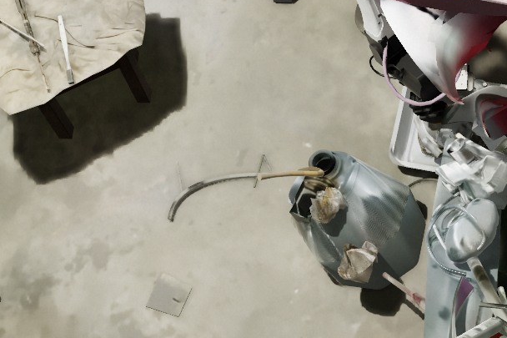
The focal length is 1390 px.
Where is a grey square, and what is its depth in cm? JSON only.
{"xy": [165, 298], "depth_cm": 283.5}
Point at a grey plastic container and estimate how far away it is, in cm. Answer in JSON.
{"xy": [363, 242], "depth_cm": 272.2}
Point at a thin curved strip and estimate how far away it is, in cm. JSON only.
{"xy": [195, 186], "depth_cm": 293.3}
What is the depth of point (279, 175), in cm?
261.0
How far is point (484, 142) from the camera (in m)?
2.92
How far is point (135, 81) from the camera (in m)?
2.96
